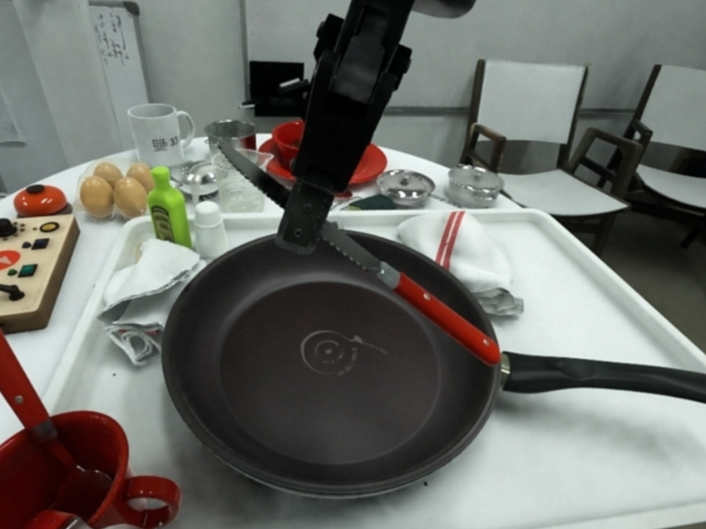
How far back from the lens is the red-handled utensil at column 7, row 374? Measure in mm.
239 millimetres
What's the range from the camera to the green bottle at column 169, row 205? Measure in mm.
478 millimetres
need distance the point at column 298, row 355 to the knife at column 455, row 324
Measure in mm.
217 millimetres
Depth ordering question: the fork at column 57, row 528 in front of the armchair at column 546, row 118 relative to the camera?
Yes
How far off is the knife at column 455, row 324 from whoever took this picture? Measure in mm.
244 millimetres
